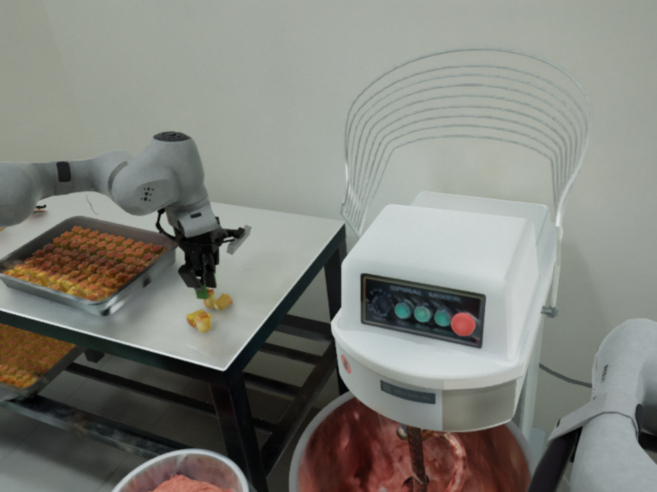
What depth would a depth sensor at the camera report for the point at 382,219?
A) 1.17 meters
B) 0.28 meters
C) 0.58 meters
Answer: A
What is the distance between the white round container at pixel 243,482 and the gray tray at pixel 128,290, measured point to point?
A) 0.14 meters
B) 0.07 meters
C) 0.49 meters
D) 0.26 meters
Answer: C
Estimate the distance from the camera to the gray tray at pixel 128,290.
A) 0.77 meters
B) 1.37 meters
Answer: B
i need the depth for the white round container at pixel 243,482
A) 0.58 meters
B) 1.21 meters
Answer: B
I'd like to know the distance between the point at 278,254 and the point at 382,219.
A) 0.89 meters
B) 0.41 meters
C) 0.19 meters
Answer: B
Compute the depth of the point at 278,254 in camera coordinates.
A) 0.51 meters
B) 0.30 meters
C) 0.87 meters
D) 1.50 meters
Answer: D
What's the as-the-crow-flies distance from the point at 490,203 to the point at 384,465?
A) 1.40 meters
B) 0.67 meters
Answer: B
